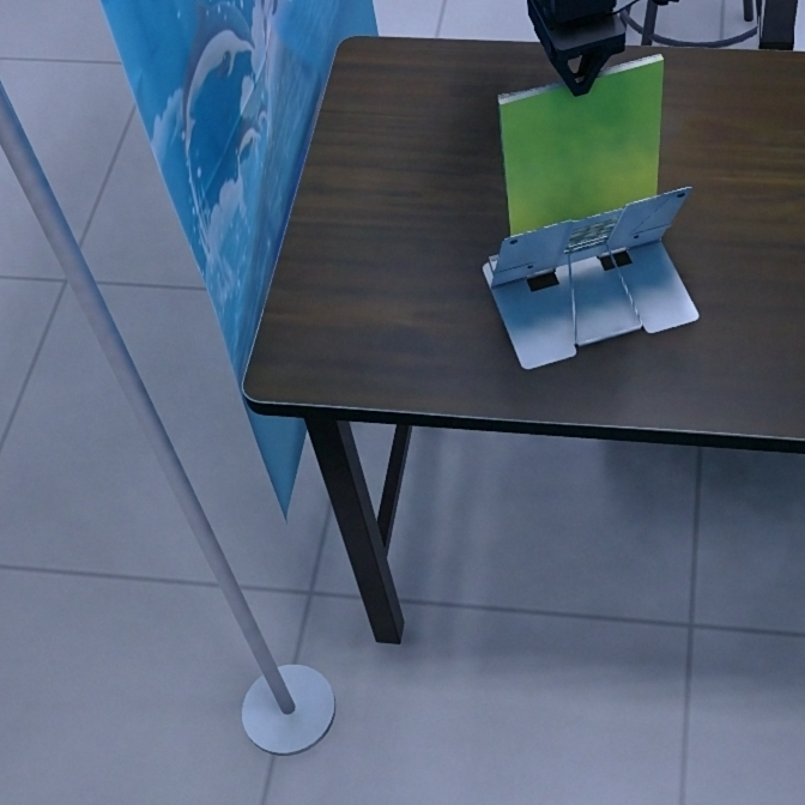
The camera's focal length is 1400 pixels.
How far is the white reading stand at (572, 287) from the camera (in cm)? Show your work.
Actual size ≈ 20.8 cm
Endpoints: (498, 309), (670, 259)
Size in pixels = sqrt((670 - 498)^2 + (309 - 259)^2) = 179 px
Depth = focal length * actual size / size in pixels = 1400 * 20.8 / 179 = 162.7 cm
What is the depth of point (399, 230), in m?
1.663
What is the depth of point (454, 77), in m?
1.814
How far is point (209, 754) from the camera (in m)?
2.070
